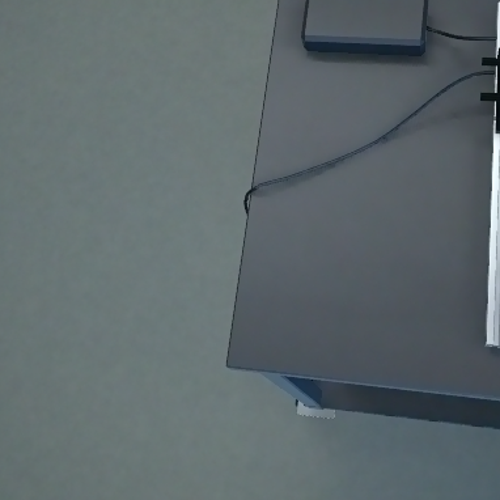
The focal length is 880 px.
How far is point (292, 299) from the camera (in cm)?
94.1
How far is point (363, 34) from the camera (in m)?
0.989
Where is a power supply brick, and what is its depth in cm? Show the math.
Pixel: (334, 28)
Endpoints: (302, 22), (426, 26)
Span in the image = √((426 − 302)² + (26 − 22)²) = 124 px
Physical span ≈ 13.9 cm
Depth = focal length × physical span ÷ span in the image = 880 × 13.9 ÷ 124 = 98.6 cm
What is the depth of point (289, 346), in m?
0.925
